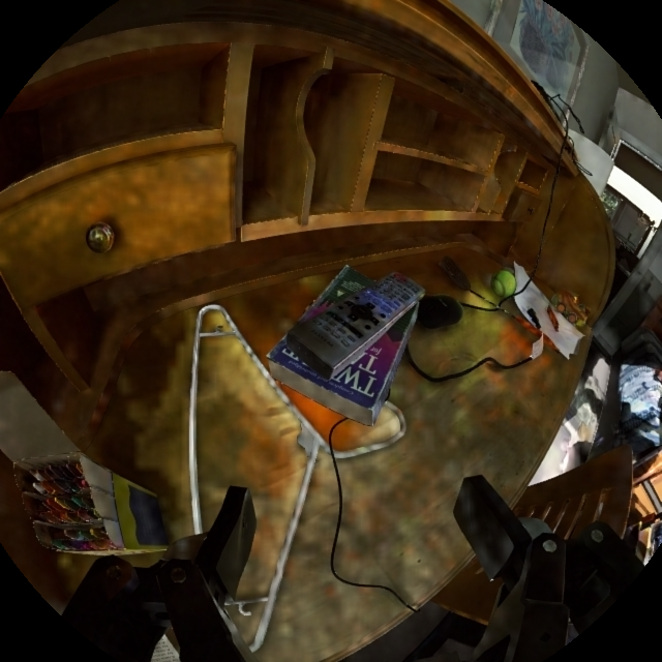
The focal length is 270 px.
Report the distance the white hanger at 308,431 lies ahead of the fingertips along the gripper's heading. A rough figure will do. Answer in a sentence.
Counting only the direction the gripper points, the white hanger at 308,431 is ahead of the jaw tips by 16 centimeters.
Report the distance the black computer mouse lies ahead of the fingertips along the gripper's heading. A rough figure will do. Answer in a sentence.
Counting only the direction the gripper points, the black computer mouse is ahead of the jaw tips by 32 centimeters.
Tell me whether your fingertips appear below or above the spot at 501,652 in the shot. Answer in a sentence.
The fingertips appear above the spot at 501,652 in the shot.
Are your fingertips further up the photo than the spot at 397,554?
Yes.
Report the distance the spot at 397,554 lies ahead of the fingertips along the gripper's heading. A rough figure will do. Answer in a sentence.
Counting only the direction the gripper points, the spot at 397,554 is ahead of the jaw tips by 7 centimeters.
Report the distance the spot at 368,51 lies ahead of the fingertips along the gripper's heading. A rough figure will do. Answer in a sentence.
Counting only the direction the gripper points, the spot at 368,51 is ahead of the jaw tips by 9 centimeters.
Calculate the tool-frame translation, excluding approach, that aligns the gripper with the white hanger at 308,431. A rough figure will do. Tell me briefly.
The gripper should go 3 centimeters left and 7 centimeters down.
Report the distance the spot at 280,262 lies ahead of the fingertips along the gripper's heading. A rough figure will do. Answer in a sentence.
Counting only the direction the gripper points, the spot at 280,262 is ahead of the jaw tips by 37 centimeters.
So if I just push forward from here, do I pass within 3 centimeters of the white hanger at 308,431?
no
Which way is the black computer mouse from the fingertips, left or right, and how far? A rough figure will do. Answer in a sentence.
Seen from the wrist camera, the black computer mouse is offset from the fingertips by 17 centimeters right.
